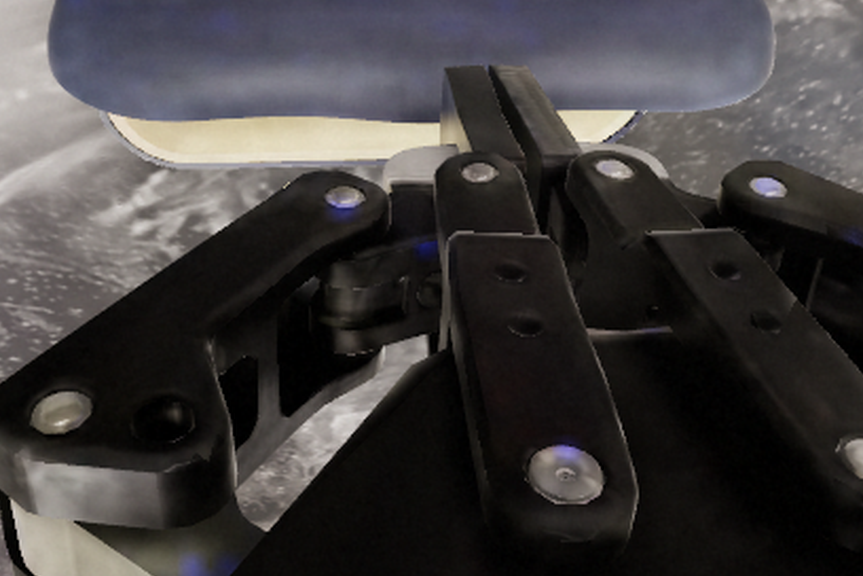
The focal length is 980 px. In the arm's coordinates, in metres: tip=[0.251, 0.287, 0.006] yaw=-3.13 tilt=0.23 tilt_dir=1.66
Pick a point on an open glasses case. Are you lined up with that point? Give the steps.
Open glasses case: at (362, 41)
Going straight down, the gripper lands at: (455, 24)
Error right in the picture ~ -0.019 m
Error up in the picture ~ -0.001 m
Picture right, in the arm's axes = (cos(yaw), sin(yaw)) = (cos(-3.13), sin(-3.13)) = (-1.000, -0.012)
Picture up, in the arm's axes = (-sin(yaw), cos(yaw)) = (0.012, -1.000)
Move = error right * picture right + error up * picture up = -0.019 * (-1.000, -0.012) + (-0.001) * (0.012, -1.000) = (0.019, 0.001) m
New position = tip + move = (0.251, 0.287) + (0.019, 0.001) = (0.270, 0.288) m
Distance to move = sqrt(0.019**2 + 0.001**2) = 0.019 m
Lined up (within 0.02 m)? 0.019 < 0.02, so yes
